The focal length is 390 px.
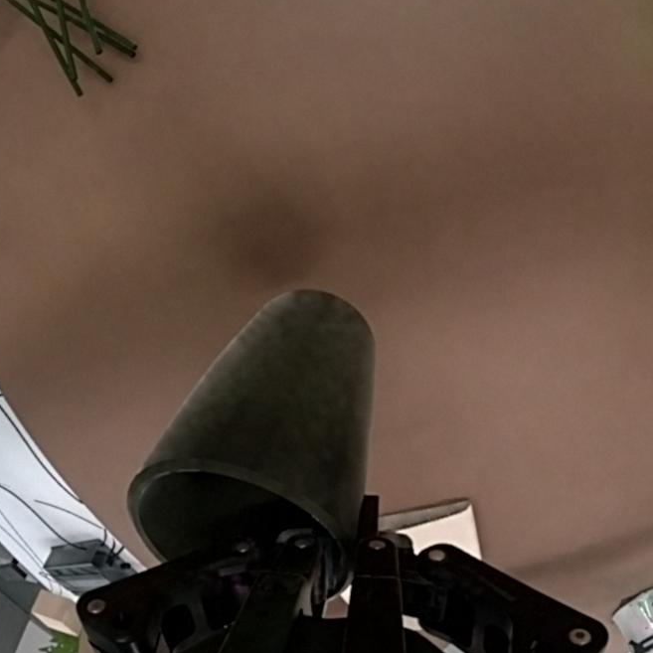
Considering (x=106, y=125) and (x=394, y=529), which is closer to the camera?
(x=106, y=125)

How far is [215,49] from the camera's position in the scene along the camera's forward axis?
286mm

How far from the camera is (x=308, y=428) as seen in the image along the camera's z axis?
0.132 metres

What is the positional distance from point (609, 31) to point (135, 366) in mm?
598

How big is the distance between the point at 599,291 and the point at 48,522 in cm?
102.3

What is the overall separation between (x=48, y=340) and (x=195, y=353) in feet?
0.740

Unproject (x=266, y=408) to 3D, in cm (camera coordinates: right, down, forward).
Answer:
(-2.1, 2.8, 13.2)

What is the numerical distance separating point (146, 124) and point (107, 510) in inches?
22.74

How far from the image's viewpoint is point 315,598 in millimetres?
99

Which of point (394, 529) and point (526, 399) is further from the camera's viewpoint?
point (394, 529)

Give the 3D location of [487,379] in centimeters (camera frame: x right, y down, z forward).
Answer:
(16.5, 5.2, 37.6)

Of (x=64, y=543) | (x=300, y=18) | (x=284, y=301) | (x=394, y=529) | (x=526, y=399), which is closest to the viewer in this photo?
(x=284, y=301)

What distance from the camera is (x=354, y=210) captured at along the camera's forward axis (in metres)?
0.331

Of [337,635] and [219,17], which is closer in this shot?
[337,635]

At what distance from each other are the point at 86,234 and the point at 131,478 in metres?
0.346

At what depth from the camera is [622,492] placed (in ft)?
1.371

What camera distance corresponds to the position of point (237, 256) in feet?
1.181

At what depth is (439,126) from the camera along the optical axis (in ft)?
0.960

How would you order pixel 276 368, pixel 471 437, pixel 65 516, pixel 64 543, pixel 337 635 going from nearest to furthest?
pixel 337 635 → pixel 276 368 → pixel 471 437 → pixel 65 516 → pixel 64 543

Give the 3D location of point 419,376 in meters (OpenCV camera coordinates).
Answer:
(0.094, 0.050, 0.385)

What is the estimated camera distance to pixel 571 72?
9.81 inches

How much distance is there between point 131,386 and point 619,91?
23.67 inches

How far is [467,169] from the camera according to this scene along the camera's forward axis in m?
0.303
